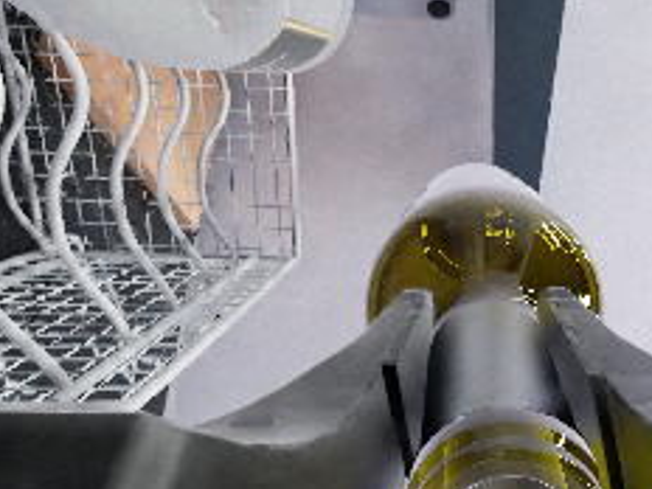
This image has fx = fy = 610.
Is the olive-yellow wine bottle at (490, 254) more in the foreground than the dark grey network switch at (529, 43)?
yes
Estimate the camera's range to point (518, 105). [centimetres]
42.9cm
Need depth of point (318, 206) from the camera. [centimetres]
63.5cm
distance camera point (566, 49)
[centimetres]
68.2cm
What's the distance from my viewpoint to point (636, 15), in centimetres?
69.1cm
